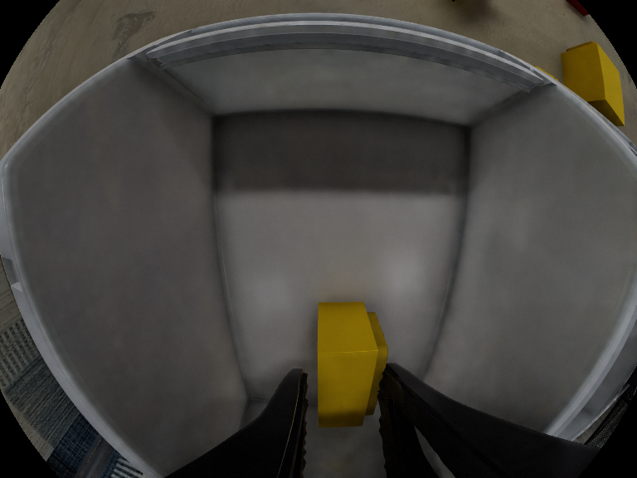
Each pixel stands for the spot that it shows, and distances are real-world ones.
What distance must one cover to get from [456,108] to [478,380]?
9.5 centimetres

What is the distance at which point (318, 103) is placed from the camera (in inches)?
2.85

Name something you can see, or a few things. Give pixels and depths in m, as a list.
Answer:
- yellow toy brick (346, 323): 0.085 m

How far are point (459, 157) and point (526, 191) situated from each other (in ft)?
0.123

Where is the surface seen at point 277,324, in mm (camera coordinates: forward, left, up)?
(103, 18, -38)

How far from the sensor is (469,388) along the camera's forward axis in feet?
0.223

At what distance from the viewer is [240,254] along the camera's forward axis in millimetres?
94

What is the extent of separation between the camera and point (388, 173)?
0.278 ft

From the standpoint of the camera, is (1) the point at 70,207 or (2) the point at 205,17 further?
(2) the point at 205,17

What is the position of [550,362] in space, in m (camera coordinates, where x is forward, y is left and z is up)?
(0.034, -0.057, -0.030)

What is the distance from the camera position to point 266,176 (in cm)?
8.6

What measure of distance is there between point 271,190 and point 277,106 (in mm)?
31

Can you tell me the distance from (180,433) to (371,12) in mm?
167

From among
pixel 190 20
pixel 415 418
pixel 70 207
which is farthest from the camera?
pixel 190 20

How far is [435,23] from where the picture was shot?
2.68 inches

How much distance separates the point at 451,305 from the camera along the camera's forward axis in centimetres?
9.5

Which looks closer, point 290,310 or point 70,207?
point 70,207

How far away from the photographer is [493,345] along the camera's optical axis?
6.0 centimetres
